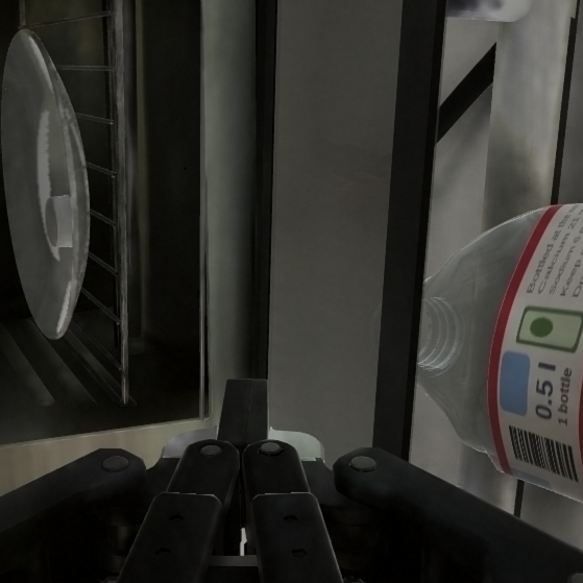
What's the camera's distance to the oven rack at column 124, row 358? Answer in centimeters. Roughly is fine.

38 centimeters

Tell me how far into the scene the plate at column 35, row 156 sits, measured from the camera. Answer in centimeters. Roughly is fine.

47 centimeters

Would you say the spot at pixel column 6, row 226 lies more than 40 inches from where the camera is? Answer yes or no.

no

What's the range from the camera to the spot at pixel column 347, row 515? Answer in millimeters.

148 millimeters

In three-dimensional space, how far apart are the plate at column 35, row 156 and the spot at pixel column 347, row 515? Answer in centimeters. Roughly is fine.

38 centimeters

